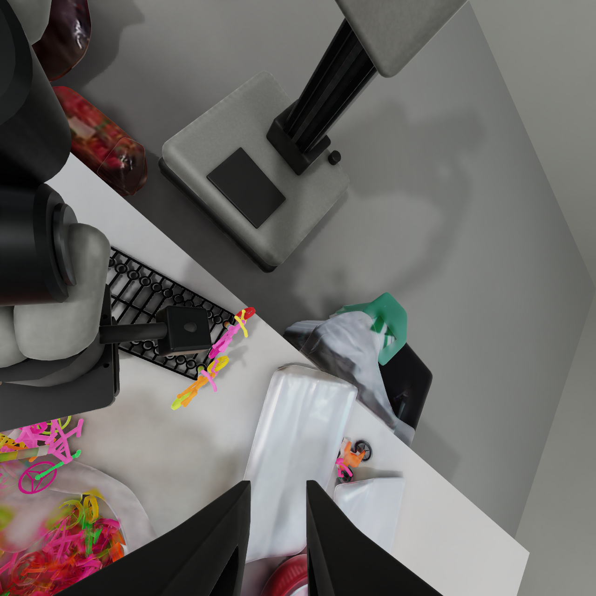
Along the camera's viewing axis, the pink toy bicycle located at <28, 452> is 10 inches out.
Along the tool axis, the black grid tray located at <151, 296> sits beyond the tool tip by 10 inches.
Before approaching the black grid tray located at <151, 296>, the arm must first move 7 inches to the left and 3 inches up.
Aligning the claw with the spot at pixel <152, 334> in the tool frame takes 4 inches to the left and 2 inches up.
